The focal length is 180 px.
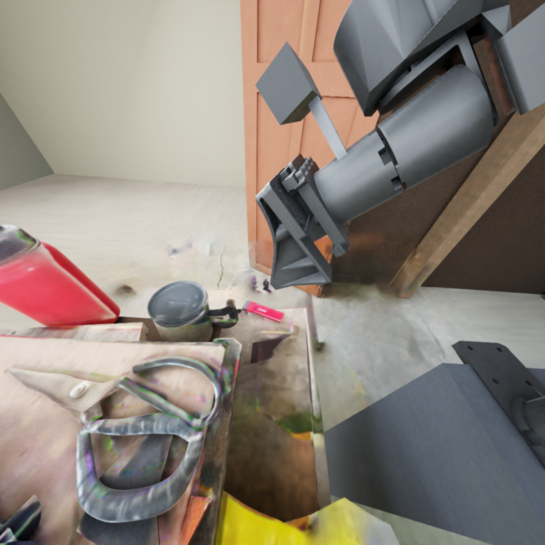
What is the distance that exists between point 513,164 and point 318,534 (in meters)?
1.258

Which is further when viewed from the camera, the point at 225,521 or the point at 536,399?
the point at 536,399

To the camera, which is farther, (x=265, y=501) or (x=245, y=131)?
(x=245, y=131)

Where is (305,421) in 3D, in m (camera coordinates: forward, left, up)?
(0.300, -0.053, -0.241)

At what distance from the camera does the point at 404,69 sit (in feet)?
0.385

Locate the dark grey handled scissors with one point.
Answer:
(107, 505)

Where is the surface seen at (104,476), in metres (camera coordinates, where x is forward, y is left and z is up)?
(0.143, 0.130, -0.158)

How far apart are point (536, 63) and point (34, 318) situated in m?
0.552

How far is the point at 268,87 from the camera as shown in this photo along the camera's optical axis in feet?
0.369

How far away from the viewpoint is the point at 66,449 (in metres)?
0.160

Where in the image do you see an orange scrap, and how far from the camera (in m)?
(192,517), 0.135 m

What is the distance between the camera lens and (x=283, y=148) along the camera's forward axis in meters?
0.830

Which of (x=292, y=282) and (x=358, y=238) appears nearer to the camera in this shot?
(x=292, y=282)

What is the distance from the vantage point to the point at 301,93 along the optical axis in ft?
0.362

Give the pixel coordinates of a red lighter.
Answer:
[258,311]

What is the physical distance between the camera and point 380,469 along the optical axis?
1.103 ft

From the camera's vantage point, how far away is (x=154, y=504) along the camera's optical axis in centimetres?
12.5

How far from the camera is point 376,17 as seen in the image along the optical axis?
0.360 feet

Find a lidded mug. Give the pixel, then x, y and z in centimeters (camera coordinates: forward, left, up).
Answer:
(175,304), at (31.2, 16.3, -5.4)

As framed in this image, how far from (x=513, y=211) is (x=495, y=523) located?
4.825ft

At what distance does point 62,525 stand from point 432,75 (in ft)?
1.364
